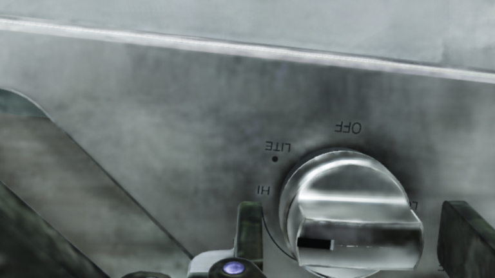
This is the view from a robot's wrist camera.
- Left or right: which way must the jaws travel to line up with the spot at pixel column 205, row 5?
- Left
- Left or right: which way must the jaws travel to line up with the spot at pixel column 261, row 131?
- Left
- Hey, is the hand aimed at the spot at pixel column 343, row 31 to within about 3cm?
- No
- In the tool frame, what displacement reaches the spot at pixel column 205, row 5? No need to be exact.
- Left: 5cm, up: 7cm, forward: 3cm
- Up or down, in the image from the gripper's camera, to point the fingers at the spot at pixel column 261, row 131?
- Up
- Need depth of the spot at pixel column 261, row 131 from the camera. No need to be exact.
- 18cm
